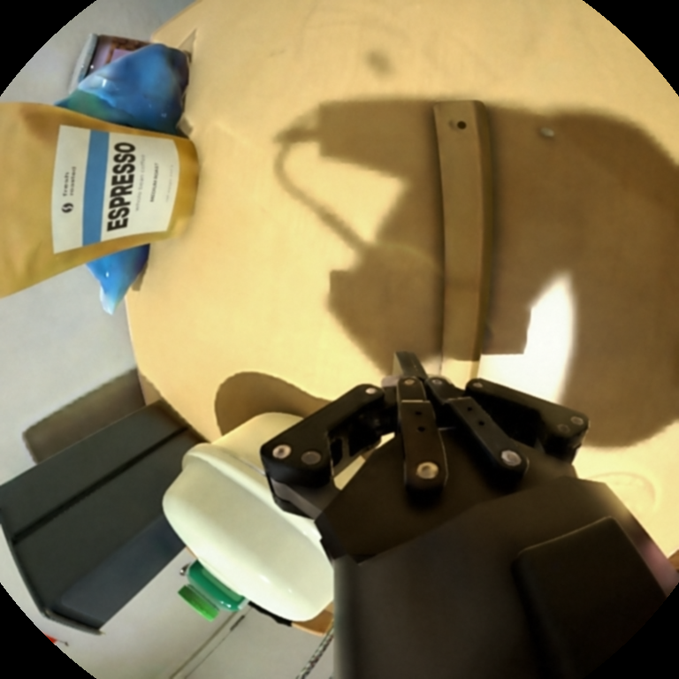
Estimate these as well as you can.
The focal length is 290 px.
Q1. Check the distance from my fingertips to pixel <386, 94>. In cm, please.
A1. 17.8 centimeters.

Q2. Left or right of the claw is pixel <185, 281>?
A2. Left.

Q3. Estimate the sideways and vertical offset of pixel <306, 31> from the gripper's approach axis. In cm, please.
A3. Left 6.6 centimeters, up 25.9 centimeters.

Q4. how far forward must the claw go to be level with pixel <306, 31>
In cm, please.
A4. 5.7 centimeters.

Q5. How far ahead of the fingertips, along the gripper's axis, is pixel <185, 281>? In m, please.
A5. 0.135 meters.

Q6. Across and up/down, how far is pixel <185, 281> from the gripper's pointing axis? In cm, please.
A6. Left 21.3 centimeters, up 3.5 centimeters.

